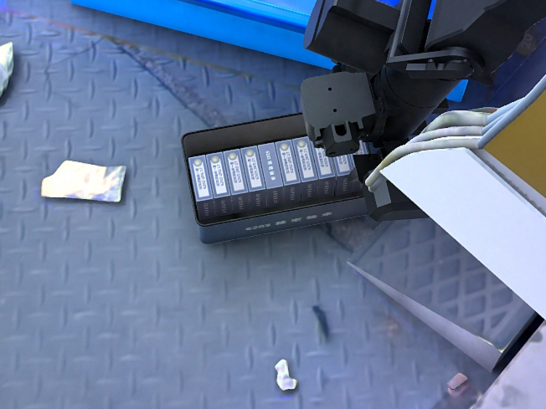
| distance from camera to the small box @ (300, 150) | 1180 mm. |
| depth reading for the white paper scrap @ (103, 182) | 1218 mm. |
| distance camera to the spot at pixel (458, 299) | 1124 mm. |
| depth at the spot at pixel (321, 151) | 1179 mm. |
| the spot at pixel (366, 388) z distance from camera | 1141 mm. |
| the spot at pixel (71, 82) z distance from camera | 1264 mm. |
| estimated depth of the spot at pixel (107, 386) | 1145 mm. |
